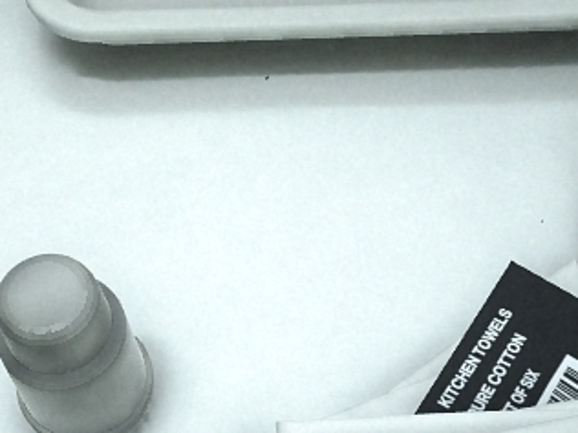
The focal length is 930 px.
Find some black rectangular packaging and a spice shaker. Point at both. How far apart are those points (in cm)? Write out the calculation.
Black rectangular packaging: at (555, 337), depth: about 27.1 cm
Spice shaker: at (94, 402), depth: about 27.6 cm
Offset across the image: about 13.7 cm
Depth offset = 27.6 - 27.1 = 0.5 cm
Straight-line distance = sqrt(offset across the image^2 + depth offset^2) = sqrt(13.7^2 + 0.5^2) = 13.7 cm
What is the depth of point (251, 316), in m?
0.322
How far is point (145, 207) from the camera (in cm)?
34.1
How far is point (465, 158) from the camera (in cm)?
34.5
